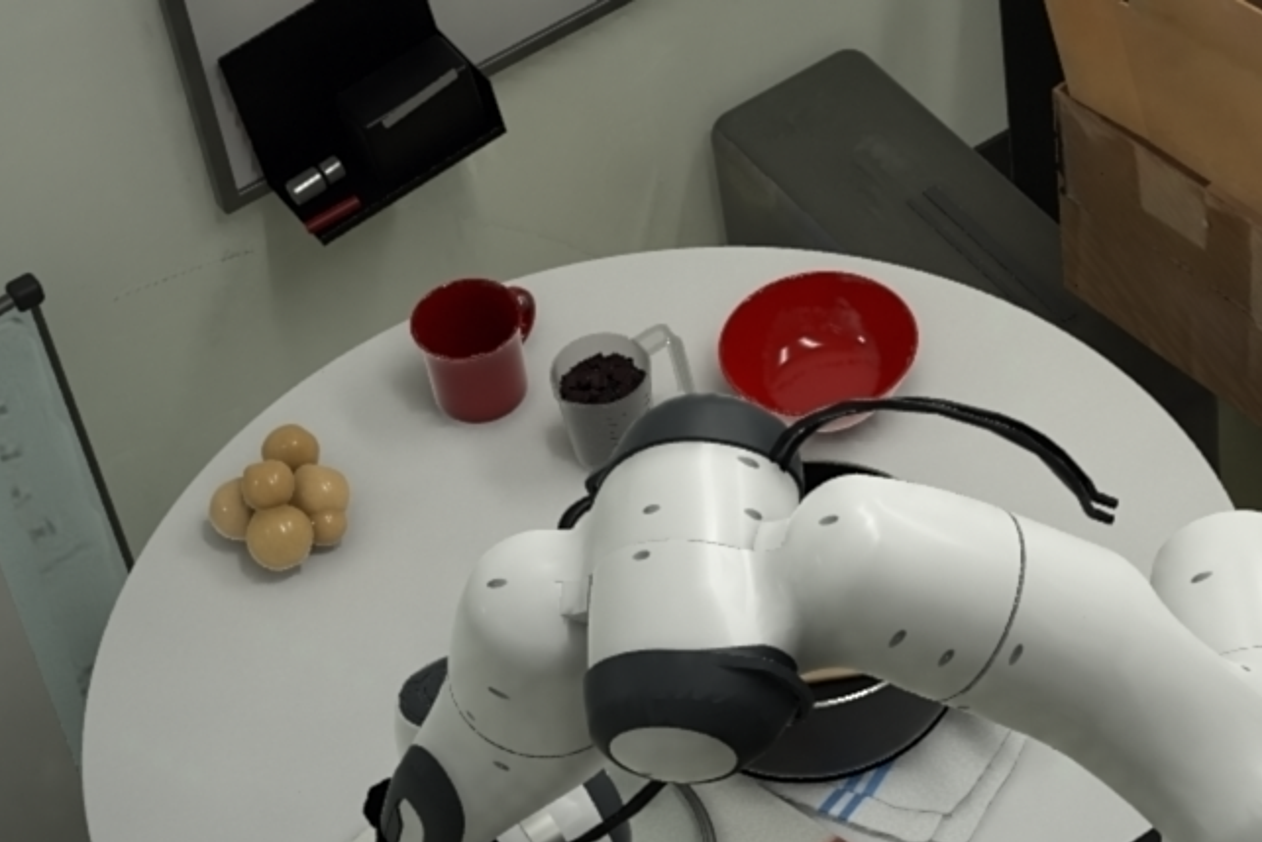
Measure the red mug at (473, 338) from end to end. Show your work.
Physical span ~ 11.7 cm
Edge pixels: (473, 278), (473, 423)
Apparent span = 423 - 278 = 145 px
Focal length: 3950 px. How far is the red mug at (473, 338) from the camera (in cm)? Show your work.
Distance from the camera = focal length * physical span / apparent span = 3950 * 11.7 / 145 = 318.7 cm
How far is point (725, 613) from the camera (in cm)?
208.3
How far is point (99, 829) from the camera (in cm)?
297.8
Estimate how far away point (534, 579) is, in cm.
216.2
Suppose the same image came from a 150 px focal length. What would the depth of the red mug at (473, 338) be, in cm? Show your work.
Distance from the camera = focal length * physical span / apparent span = 150 * 11.7 / 145 = 12.1 cm
